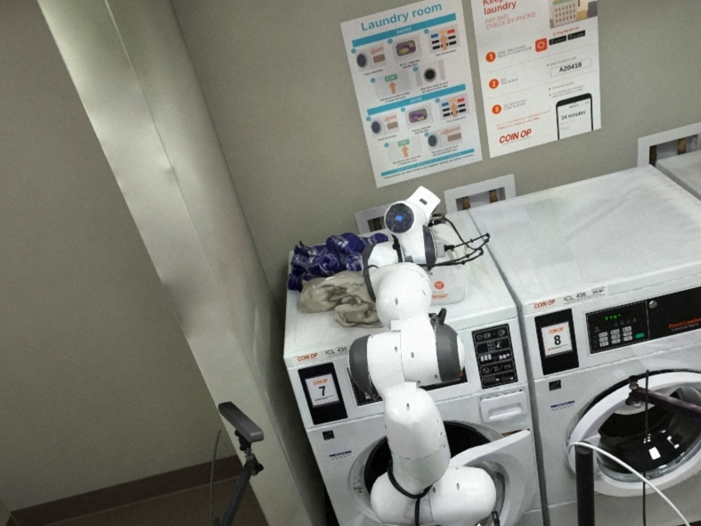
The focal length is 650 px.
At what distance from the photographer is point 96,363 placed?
8.845 ft

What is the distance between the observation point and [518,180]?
99.19 inches

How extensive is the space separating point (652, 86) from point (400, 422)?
6.094 ft

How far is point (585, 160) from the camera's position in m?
2.510

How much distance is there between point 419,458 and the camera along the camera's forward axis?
118.1 centimetres

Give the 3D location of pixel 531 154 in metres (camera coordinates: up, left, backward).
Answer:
(0.407, -0.681, -2.475)

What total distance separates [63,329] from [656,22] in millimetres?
2484

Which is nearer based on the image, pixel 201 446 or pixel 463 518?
pixel 463 518

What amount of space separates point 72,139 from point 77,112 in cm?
9.8

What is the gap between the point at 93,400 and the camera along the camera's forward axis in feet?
9.132

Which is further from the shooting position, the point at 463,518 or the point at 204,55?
the point at 204,55

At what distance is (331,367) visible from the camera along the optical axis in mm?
1891

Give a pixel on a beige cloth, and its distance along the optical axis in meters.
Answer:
(324, 296), 1.981 meters

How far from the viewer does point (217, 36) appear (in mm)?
2158

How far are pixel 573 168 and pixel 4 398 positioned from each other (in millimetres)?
2490

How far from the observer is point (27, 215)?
236.7 cm

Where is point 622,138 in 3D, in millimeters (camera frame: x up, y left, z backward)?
(469, -1027, -2485)

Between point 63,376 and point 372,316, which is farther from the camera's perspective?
point 63,376
